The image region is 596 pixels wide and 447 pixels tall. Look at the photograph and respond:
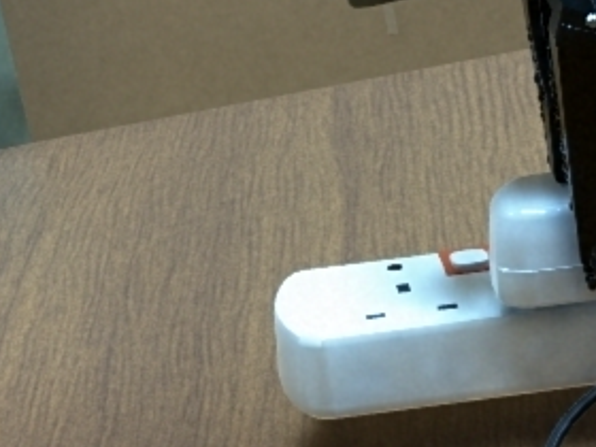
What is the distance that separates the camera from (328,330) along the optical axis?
1.046 metres

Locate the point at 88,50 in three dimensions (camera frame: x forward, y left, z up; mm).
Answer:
(1528, 92, 76)

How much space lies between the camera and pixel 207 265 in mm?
1310

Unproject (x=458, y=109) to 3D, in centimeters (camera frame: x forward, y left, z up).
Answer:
(145.2, -6.7, 4.8)

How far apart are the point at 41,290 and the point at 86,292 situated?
23 millimetres

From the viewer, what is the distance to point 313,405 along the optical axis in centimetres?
105.1

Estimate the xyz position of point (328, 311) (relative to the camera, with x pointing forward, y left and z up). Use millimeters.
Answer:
(1062, -9, -27)

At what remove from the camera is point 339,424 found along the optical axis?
3.648ft

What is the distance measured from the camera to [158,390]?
118.0 cm

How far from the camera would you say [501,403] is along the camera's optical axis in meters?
1.101

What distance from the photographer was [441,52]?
1.526m

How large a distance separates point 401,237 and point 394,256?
23mm

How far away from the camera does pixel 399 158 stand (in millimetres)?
1398

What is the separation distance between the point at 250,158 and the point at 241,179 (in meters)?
0.030

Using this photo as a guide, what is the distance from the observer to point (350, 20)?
4.995 feet
